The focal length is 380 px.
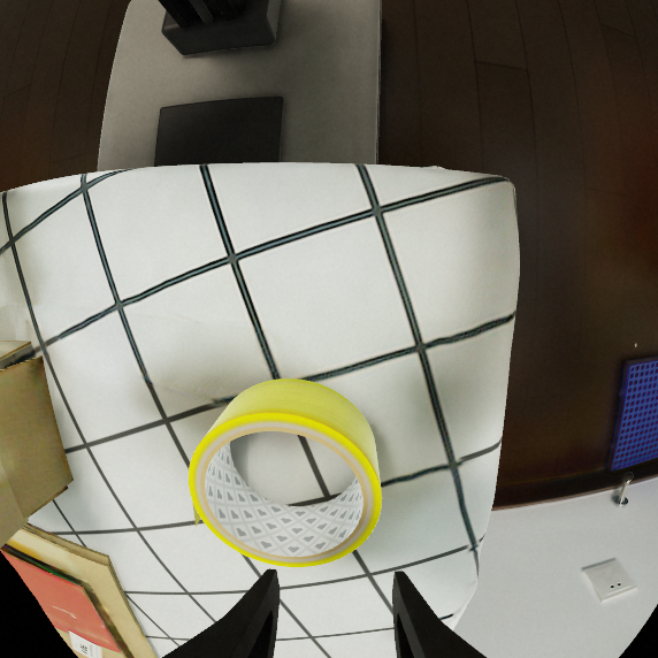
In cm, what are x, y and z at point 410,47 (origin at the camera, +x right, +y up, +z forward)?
(15.9, 57.7, 61.8)

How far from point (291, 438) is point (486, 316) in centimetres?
12.5

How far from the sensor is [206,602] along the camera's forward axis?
0.801 feet

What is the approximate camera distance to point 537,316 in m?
0.715

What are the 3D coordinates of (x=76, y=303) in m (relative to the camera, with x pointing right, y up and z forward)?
(-0.156, 0.015, 0.199)

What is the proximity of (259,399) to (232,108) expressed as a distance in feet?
1.572

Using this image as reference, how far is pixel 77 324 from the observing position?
0.202 meters

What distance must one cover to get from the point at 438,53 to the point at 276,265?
729 millimetres

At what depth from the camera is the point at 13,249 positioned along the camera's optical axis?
7.67 inches

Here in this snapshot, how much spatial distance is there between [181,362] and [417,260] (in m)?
0.139

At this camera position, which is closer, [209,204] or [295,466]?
[209,204]

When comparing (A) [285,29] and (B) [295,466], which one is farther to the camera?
(A) [285,29]

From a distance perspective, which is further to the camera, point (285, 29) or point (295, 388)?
point (285, 29)

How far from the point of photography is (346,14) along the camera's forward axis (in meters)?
0.443

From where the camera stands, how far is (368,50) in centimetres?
46.1

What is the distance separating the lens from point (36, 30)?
0.620 m

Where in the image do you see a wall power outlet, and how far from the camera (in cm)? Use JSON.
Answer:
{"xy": [601, 578], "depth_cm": 45.0}

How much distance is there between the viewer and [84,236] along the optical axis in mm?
191
